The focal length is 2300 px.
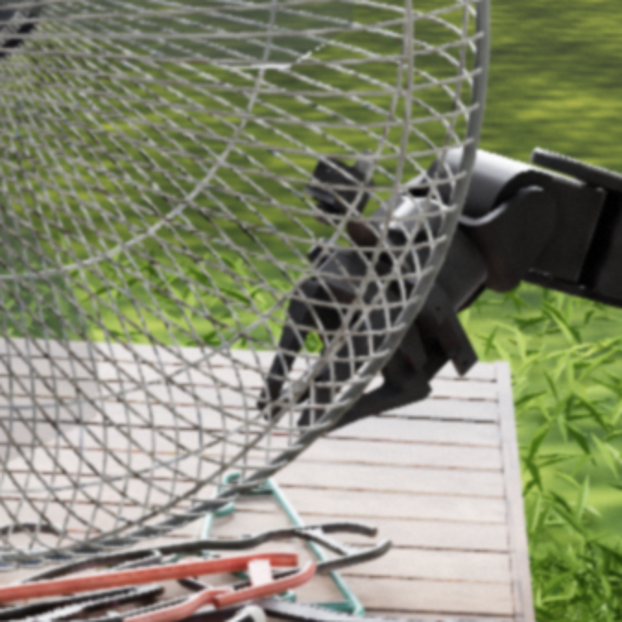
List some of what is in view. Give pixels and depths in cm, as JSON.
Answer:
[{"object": "black hanger", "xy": [19, 621], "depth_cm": 116.3}]

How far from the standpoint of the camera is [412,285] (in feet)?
4.152

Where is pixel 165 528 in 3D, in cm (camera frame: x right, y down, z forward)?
(-5.3, 7.9, 84.1)

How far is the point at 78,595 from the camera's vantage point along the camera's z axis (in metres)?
1.243

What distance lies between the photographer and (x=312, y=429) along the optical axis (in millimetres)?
812

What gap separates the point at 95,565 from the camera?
127.7cm

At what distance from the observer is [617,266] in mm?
1374

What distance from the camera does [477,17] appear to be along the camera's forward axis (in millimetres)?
753

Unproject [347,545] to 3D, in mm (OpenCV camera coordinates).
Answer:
(21, 132, 1302)

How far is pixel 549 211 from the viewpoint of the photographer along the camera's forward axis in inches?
51.85

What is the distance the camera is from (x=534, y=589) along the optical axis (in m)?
2.395
